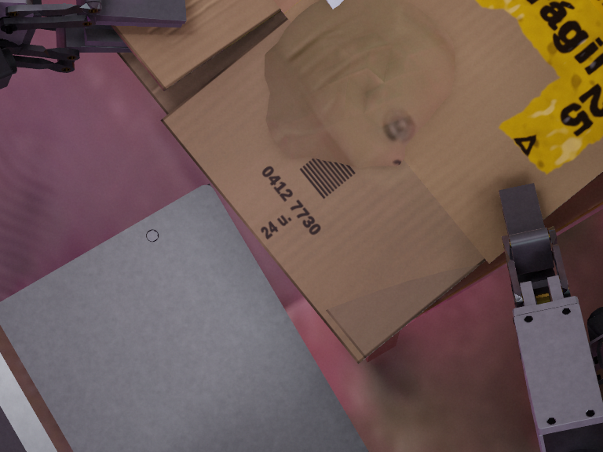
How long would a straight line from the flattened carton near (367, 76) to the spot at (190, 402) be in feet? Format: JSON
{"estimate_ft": 1.7}

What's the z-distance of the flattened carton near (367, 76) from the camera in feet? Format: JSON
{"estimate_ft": 6.6}

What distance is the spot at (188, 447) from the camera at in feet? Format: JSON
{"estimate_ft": 8.0}

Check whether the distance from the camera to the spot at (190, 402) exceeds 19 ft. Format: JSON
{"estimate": false}

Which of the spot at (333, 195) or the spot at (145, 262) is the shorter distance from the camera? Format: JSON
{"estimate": "spot at (333, 195)"}

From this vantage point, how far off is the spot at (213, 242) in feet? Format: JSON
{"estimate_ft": 8.1}

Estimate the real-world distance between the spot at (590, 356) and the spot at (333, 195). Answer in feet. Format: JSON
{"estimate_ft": 0.8}

